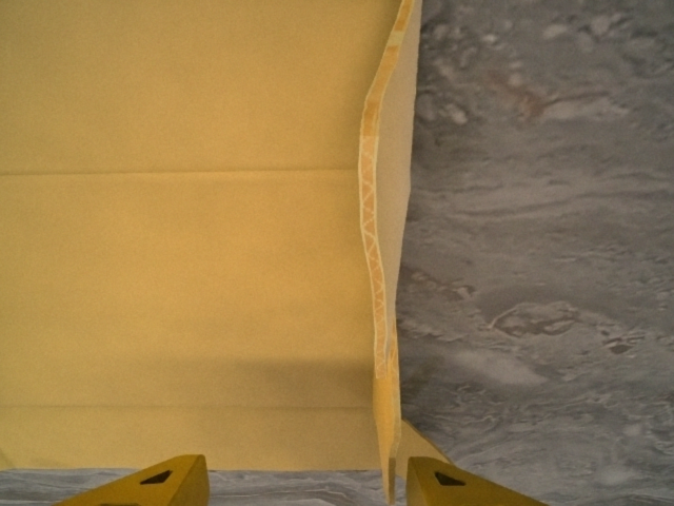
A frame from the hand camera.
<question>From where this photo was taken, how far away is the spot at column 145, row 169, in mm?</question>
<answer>99 mm.</answer>
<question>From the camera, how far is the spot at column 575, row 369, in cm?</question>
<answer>16 cm.</answer>
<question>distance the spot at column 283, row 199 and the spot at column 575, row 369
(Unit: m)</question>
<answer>0.11 m.</answer>
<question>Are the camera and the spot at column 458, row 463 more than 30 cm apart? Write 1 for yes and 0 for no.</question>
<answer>0</answer>
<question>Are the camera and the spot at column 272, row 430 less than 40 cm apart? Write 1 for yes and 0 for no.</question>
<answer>1</answer>
